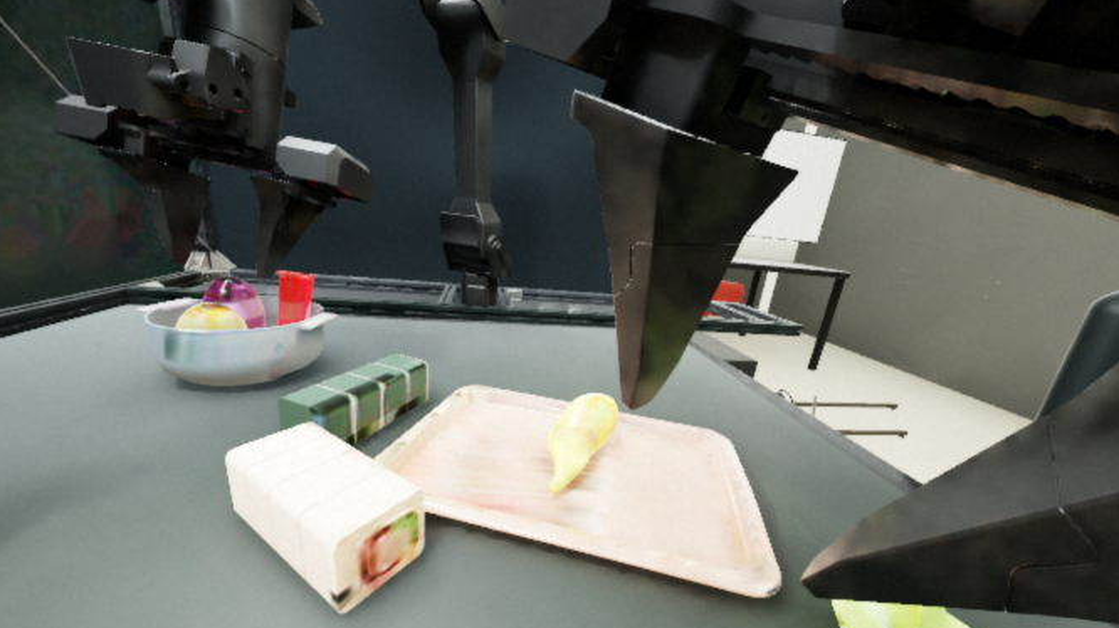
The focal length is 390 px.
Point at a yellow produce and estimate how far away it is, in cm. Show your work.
Pixel: (600, 415)
Edge pixels: (555, 423), (592, 454)
Span in pixels = √((592 - 555)² + (454 - 423)²) = 48 px
True span ≈ 3.2 cm
Depth = focal length · true span / span in pixels = 390 · 3.2 / 48 = 26.0 cm
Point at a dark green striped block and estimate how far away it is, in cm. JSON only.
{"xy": [340, 415], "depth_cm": 24.0}
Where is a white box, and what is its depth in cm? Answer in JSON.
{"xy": [345, 528], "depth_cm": 14.8}
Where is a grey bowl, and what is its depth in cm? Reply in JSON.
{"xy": [227, 360], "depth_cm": 29.3}
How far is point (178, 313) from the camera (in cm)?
33.9
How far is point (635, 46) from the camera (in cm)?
7.6
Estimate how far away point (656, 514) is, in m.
0.224
